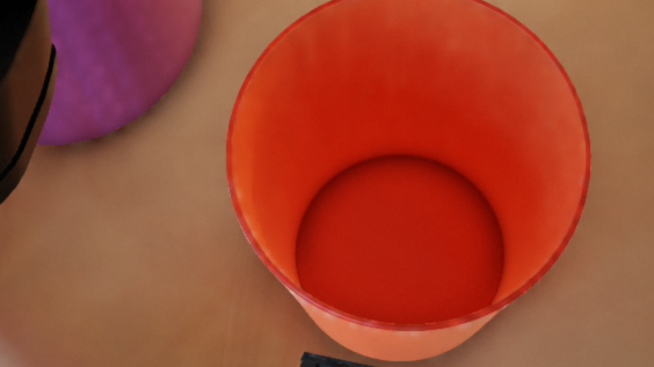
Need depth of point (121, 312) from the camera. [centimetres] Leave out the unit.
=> 48
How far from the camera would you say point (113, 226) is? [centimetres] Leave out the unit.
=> 49
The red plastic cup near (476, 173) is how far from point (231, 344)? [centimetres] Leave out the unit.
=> 7
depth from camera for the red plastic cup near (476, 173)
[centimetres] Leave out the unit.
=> 48
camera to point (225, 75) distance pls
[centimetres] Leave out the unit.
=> 50
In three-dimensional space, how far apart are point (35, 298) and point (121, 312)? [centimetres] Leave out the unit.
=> 2
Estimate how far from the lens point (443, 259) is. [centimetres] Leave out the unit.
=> 48
